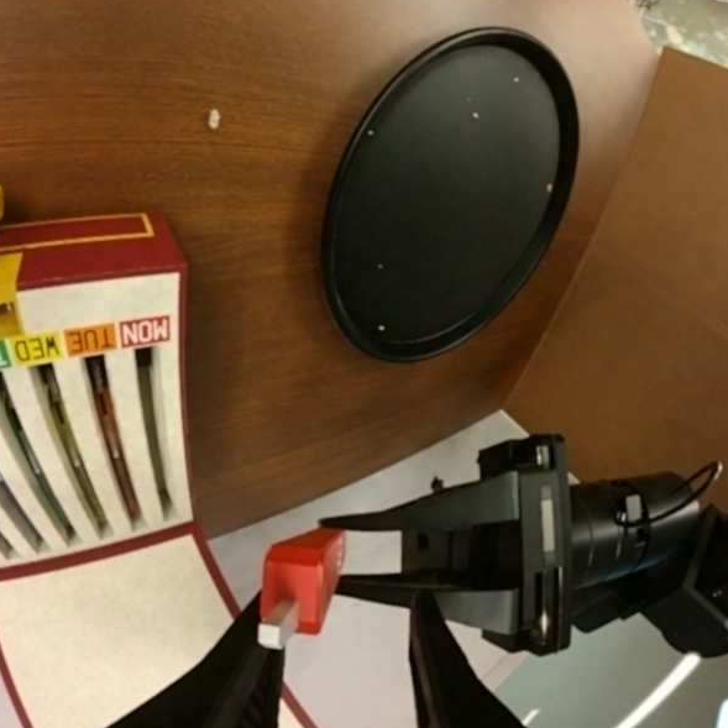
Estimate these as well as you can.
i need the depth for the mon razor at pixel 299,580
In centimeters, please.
Around 6.6 cm
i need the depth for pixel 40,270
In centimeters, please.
Around 13.3 cm
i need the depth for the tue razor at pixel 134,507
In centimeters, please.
Around 26.0 cm
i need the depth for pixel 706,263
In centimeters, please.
Around 47.1 cm
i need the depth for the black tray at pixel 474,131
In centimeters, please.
Around 30.8 cm
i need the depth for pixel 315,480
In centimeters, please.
Around 55.0 cm
